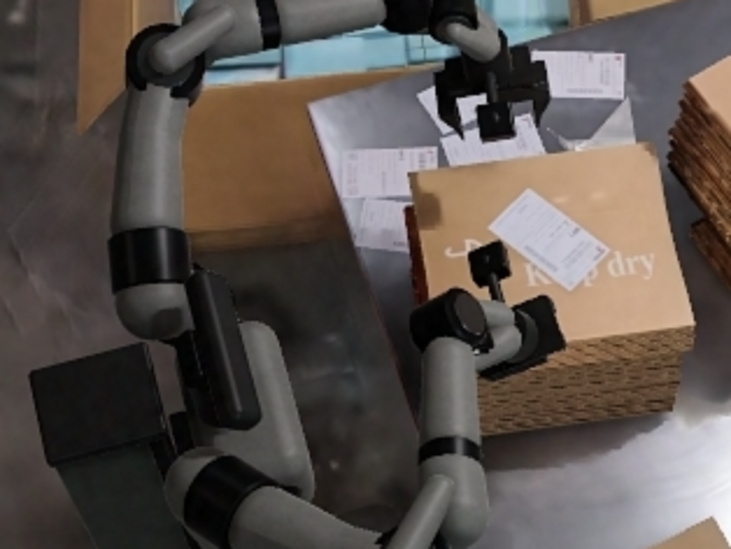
Question: Check if the white shipping label @ (562, 252) is closer to camera than the surface at (278, 196). True or false?
Answer: True

Question: The surface at (394, 98) or the surface at (126, 271): which one is farther away from the camera?
Answer: The surface at (394, 98)

Question: What depth would a depth sensor at the camera report for the surface at (117, 170)?
Answer: 2.21 m

Question: I want to know how far the surface at (105, 536) is from the camera.
Answer: 2.29 m

Question: Estimate the distance between the camera and the surface at (594, 201).
Answer: 2.47 m

Question: How far away does the surface at (178, 82) sit from the point where this was shot?
Answer: 2.22 m

Question: Tell me how far it is between the white shipping label @ (562, 252) and the surface at (178, 82).
Answer: 0.52 m

